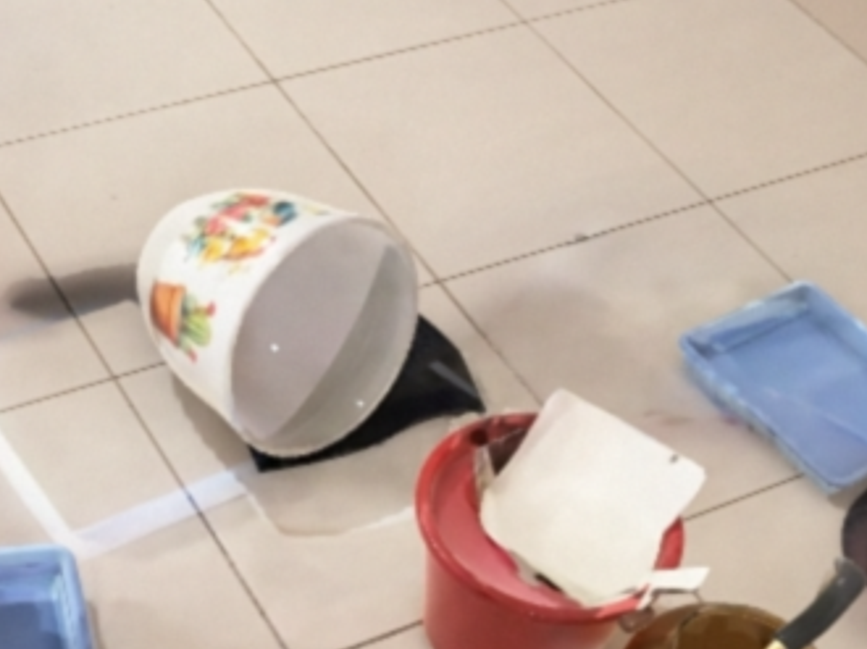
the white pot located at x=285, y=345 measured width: 28 centimeters
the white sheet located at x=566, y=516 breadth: 15 centimeters
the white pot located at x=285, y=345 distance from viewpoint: 177 centimeters
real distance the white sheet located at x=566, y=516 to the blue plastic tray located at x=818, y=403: 53 centimeters
